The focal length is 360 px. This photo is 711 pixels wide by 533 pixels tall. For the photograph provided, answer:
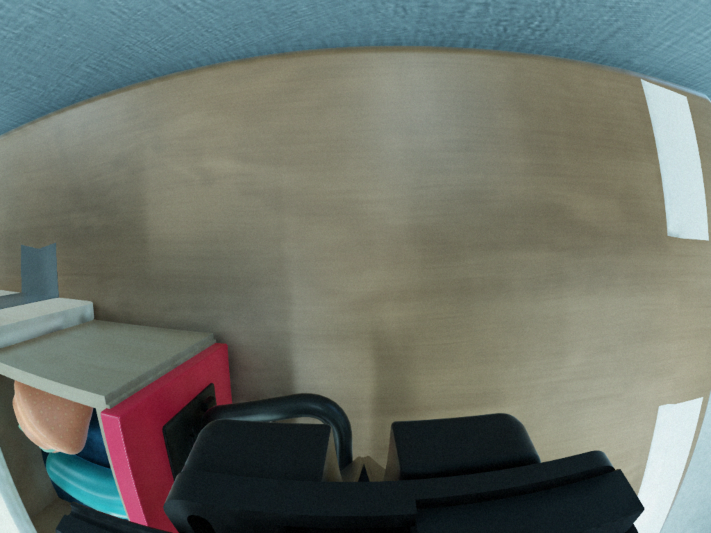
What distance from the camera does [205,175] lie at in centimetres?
16.5

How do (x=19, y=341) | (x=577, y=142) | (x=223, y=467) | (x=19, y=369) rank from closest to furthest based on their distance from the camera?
1. (x=223, y=467)
2. (x=19, y=369)
3. (x=19, y=341)
4. (x=577, y=142)

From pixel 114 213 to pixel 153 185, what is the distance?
30mm

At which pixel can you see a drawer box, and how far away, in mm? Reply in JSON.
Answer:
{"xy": [32, 318], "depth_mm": 123}

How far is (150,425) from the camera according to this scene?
0.325ft

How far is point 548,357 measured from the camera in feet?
0.53

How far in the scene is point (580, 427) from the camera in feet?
0.53

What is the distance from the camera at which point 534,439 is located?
164 mm

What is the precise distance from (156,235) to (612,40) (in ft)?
0.86

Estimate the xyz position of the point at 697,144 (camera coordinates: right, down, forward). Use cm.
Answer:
(21.1, -7.5, 14.6)

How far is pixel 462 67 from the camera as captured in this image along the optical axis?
0.15m

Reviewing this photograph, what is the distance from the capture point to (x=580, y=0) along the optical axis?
10.8 centimetres

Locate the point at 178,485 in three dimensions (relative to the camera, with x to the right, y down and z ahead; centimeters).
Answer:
(-2.2, 2.7, 3.6)

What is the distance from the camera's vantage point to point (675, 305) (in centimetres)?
15.4

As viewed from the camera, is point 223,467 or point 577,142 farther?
point 577,142

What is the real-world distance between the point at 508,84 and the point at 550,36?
4.1cm

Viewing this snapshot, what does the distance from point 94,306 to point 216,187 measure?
4.14 inches

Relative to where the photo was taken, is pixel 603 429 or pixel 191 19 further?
pixel 603 429
